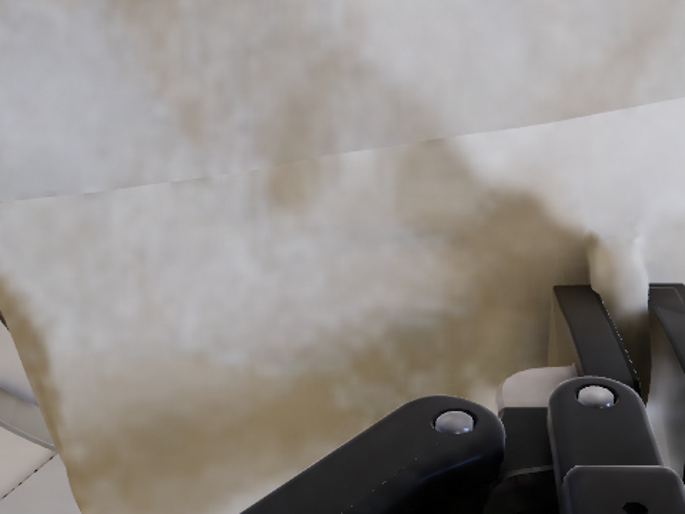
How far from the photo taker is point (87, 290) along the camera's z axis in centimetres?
17.7

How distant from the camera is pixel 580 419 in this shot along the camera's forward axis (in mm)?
118

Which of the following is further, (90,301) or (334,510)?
(90,301)

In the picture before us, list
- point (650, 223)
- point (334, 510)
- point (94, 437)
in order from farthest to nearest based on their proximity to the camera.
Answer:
point (94, 437) → point (650, 223) → point (334, 510)

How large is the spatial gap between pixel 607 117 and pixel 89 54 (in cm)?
9.8

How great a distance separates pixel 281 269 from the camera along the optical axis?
182 millimetres

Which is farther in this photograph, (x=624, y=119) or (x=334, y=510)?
(x=624, y=119)

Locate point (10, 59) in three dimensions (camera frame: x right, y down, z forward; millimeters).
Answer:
(-62, -37, 186)

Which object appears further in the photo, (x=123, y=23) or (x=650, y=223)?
(x=123, y=23)

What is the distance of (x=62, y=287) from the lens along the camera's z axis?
0.176m

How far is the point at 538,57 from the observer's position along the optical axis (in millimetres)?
180

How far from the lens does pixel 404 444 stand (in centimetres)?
11.5

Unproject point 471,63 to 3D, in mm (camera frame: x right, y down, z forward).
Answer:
(24, -36, 180)

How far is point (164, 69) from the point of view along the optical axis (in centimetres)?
18.9

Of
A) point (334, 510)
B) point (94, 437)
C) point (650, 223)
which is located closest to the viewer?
point (334, 510)

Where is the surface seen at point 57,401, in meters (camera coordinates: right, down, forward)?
(-0.053, 0.027, 0.183)

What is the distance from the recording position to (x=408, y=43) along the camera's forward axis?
7.26 inches

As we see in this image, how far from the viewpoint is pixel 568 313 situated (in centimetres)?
15.3

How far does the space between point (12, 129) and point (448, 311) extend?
85 mm

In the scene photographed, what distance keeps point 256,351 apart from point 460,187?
47 mm

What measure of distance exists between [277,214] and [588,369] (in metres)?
0.069

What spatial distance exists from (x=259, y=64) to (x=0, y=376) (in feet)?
1.522
